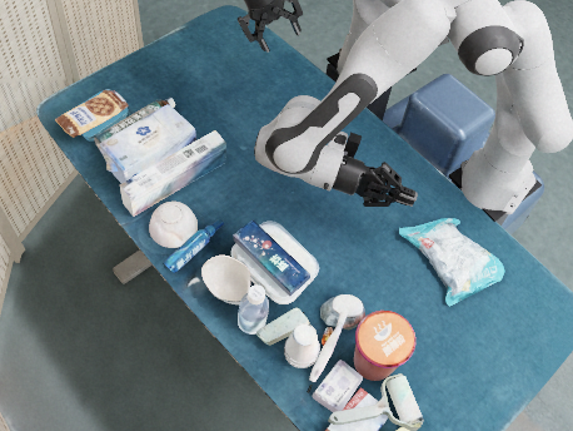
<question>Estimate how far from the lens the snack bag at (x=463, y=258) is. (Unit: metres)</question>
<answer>1.40 meters</answer>
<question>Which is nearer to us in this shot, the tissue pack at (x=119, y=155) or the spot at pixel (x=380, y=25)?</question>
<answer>the spot at pixel (x=380, y=25)</answer>
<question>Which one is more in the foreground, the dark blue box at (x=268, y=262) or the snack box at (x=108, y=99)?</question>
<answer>the dark blue box</answer>
